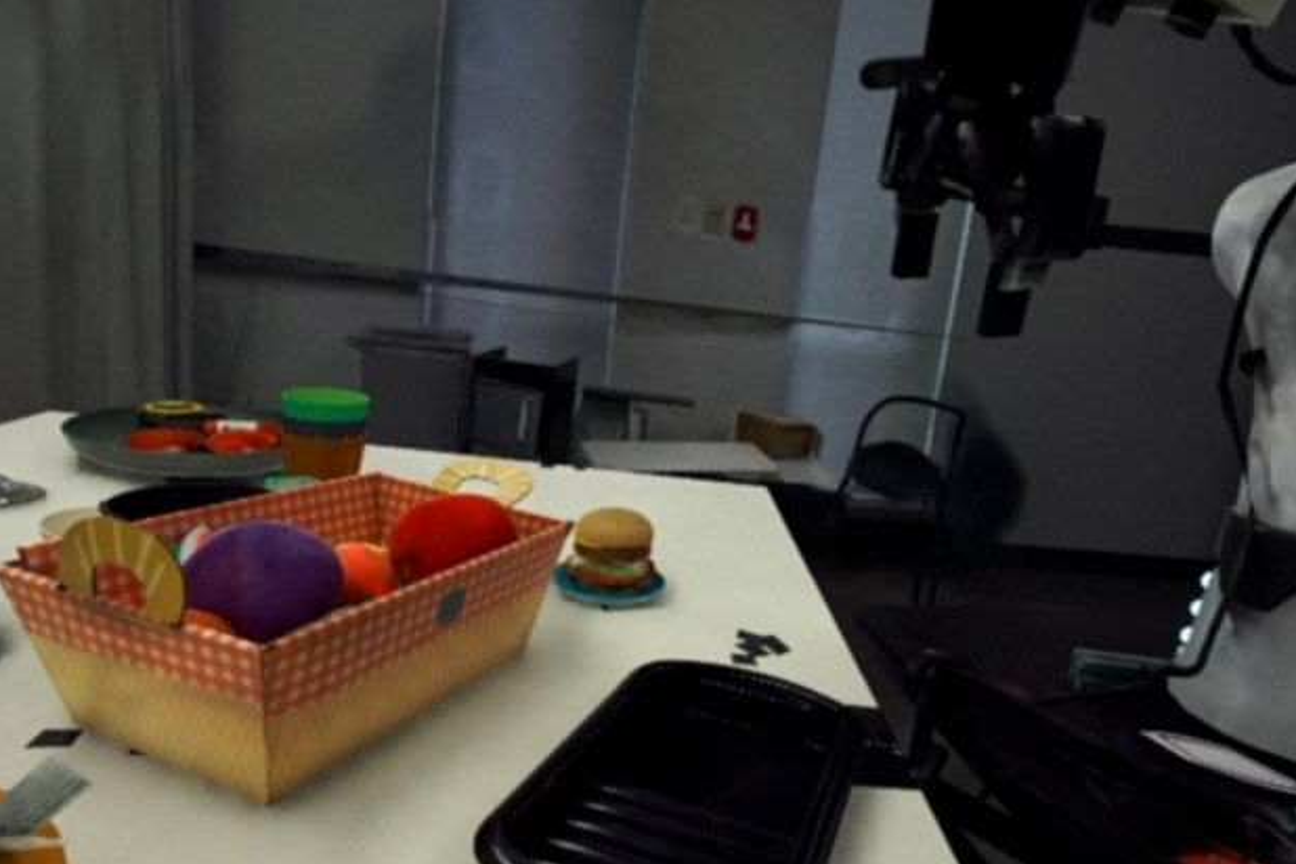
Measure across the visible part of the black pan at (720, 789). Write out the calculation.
Real span ≈ 15.0 cm
Opposite edges: (545, 759), (828, 857)
Apparent span = √((828 − 545)² + (857 − 759)²) = 299 px
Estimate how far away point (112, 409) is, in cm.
102.2
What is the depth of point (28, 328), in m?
1.734
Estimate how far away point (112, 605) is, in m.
0.422
